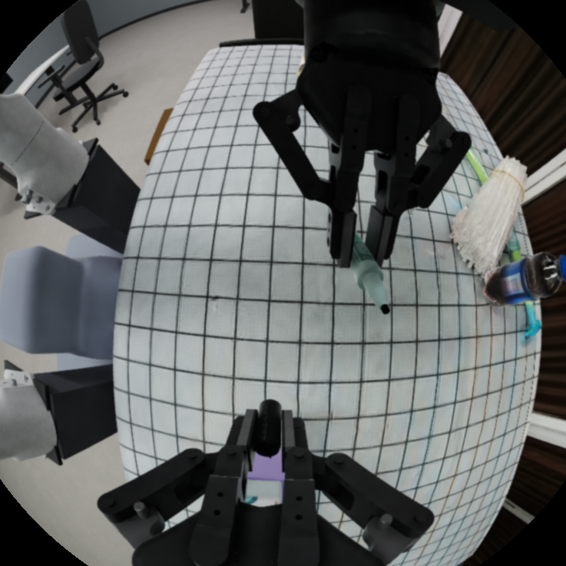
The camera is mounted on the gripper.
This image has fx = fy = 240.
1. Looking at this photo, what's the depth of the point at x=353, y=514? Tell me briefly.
Looks like 6.7 centimetres.
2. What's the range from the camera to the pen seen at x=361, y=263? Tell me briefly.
Somewhere near 13.2 centimetres.
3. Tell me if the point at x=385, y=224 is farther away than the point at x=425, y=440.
no
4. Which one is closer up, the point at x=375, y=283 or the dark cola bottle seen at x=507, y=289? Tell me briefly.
The point at x=375, y=283, by the look of it.
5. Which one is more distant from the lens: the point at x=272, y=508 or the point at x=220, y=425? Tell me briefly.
Looks like the point at x=220, y=425.
